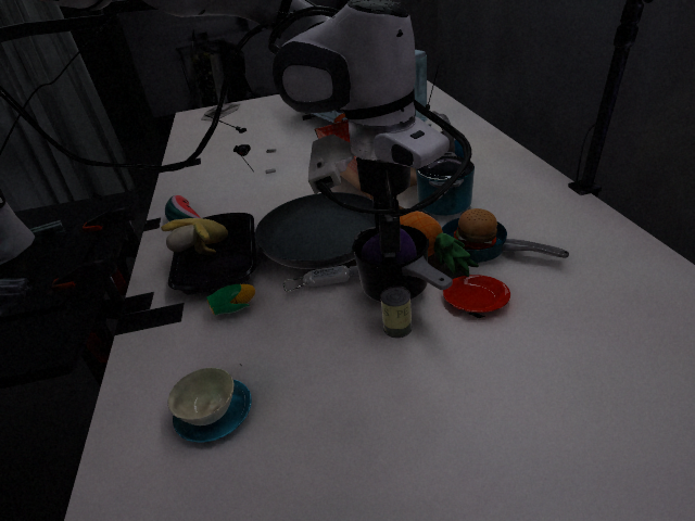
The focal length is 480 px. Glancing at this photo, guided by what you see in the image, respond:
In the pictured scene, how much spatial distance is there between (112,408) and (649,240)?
878 millimetres

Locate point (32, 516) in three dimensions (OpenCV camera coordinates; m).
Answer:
(-0.891, 0.723, 1.363)

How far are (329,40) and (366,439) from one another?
1.536 feet

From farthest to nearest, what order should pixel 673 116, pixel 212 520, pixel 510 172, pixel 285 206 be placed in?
pixel 673 116 → pixel 510 172 → pixel 285 206 → pixel 212 520

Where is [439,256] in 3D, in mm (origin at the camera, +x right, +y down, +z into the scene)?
(152, -6, 797)

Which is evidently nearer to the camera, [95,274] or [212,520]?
[212,520]

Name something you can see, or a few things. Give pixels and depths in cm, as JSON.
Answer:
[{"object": "yellow plush banana", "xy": [202, 236], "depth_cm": 87.0}, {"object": "small green can", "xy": [399, 304], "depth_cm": 66.3}, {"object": "blue frying pan", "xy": [496, 250], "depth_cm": 81.0}, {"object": "red round dish", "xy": [487, 291], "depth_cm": 75.4}]

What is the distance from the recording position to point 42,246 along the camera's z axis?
0.98 meters

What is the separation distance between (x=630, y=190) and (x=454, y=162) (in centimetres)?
85.9

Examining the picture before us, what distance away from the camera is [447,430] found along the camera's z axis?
565 millimetres

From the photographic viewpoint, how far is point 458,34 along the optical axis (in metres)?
2.33

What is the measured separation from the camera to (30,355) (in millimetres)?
731

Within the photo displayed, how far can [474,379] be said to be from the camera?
621 mm

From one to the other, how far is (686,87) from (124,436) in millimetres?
1450

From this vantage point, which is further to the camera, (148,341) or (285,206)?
(285,206)

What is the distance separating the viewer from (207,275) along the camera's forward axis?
881 millimetres

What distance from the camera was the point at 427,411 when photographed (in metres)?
0.59

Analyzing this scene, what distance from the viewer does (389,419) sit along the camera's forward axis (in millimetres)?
586
